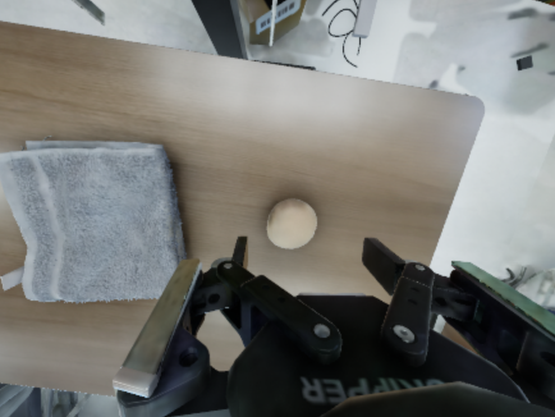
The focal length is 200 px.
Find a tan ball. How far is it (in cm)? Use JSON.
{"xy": [281, 221], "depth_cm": 19.3}
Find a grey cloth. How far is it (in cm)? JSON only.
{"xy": [127, 242], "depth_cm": 21.7}
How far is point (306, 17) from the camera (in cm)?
78.8
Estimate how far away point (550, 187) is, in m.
0.912
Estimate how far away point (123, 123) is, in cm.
20.7
